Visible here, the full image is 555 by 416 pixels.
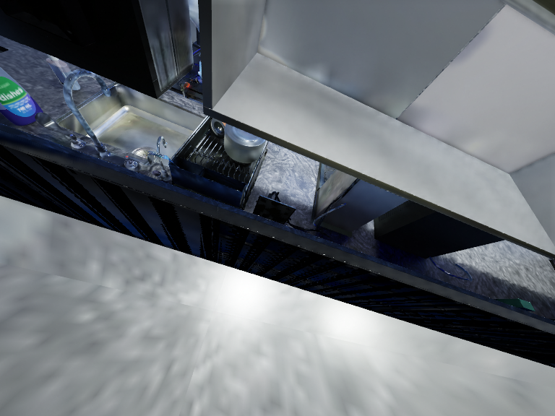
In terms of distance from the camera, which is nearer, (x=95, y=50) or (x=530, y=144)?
(x=95, y=50)

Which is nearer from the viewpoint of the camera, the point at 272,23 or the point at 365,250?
the point at 272,23

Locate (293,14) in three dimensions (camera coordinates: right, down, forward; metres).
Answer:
(0.038, -0.472, 0.446)

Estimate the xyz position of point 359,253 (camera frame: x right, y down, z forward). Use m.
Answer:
(0.340, 0.190, 0.760)

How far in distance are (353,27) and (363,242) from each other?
0.812 m

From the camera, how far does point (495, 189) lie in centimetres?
55.8

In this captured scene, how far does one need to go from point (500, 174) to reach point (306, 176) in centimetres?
71.8

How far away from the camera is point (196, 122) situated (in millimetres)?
1046

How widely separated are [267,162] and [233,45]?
641 millimetres

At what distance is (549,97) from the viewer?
1.523 feet

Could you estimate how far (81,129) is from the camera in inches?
33.95

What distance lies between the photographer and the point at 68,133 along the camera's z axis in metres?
0.674

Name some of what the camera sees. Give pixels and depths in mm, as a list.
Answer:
- faucet (111, 157): 723 mm
- black rectangular container (219, 189): 662 mm

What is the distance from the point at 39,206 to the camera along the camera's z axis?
1.252m

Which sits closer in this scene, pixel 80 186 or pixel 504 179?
pixel 504 179

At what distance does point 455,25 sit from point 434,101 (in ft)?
0.544

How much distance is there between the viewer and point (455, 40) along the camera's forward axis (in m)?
0.421

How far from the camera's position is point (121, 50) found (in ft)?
1.092
